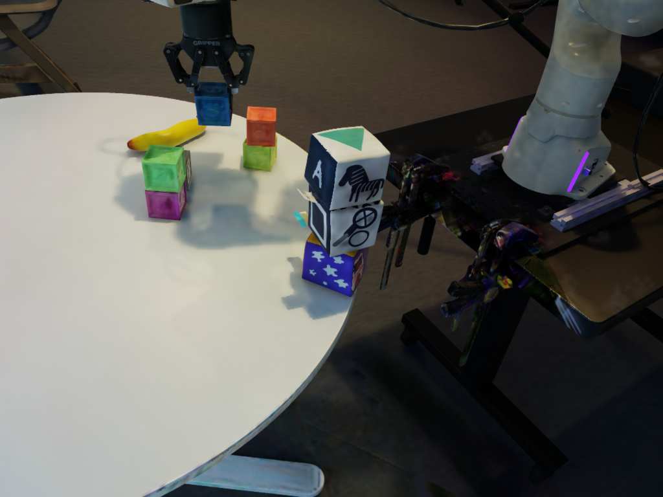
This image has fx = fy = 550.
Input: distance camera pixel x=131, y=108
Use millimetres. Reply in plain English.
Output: I'd say 1208 millimeters.
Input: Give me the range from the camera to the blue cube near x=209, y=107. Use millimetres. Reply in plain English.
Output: Its depth is about 894 millimeters.
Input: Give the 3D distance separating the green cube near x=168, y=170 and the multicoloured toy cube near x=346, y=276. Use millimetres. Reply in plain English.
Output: Roughly 331 millimeters.
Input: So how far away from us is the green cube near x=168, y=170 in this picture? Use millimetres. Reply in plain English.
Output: About 862 millimeters from the camera.
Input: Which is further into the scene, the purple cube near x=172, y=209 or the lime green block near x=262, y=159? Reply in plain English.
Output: the lime green block
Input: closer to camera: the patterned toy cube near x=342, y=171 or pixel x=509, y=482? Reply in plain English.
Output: I'd say the patterned toy cube near x=342, y=171.
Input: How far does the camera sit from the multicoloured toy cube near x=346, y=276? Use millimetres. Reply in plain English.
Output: It's about 791 millimeters away.
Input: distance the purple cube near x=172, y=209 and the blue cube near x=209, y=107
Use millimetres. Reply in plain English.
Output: That's roughly 178 millimeters.
